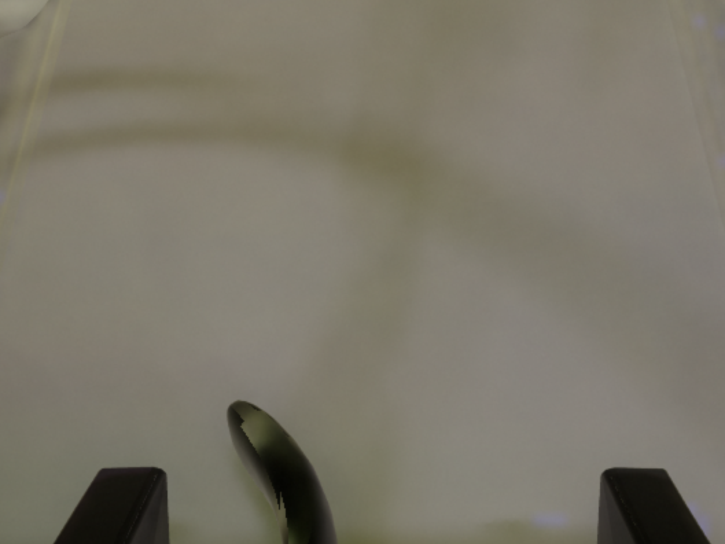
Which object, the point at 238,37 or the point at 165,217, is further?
the point at 238,37

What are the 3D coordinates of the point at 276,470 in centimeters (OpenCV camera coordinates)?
(-1.3, 2.9, 15.4)

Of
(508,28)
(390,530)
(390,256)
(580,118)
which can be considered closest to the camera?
(390,530)

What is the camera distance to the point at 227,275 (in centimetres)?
24.8

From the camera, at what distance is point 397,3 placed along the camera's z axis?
302mm

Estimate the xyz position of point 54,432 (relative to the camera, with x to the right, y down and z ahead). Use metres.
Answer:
(-0.066, 0.034, 0.227)

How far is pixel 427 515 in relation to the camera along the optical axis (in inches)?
8.26

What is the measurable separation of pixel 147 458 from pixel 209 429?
0.046ft

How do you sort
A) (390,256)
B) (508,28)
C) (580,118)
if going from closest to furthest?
1. (390,256)
2. (580,118)
3. (508,28)

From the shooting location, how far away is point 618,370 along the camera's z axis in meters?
0.226

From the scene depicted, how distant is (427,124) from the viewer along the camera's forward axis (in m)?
0.273

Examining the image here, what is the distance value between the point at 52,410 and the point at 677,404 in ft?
0.441

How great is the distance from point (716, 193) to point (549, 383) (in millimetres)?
68

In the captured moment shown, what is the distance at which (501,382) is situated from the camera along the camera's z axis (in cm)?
22.6

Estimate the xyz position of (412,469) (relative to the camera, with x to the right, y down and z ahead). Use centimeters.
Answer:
(1.0, 4.0, 21.6)

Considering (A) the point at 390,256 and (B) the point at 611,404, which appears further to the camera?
(A) the point at 390,256

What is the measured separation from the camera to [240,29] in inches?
11.81

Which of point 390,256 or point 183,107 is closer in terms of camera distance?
point 390,256

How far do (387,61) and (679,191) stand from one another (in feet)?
0.285

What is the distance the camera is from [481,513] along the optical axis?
0.209m

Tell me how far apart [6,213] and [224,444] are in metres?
0.092

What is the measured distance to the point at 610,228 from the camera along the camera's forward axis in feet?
0.814

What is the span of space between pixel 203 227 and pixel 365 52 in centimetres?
7.2
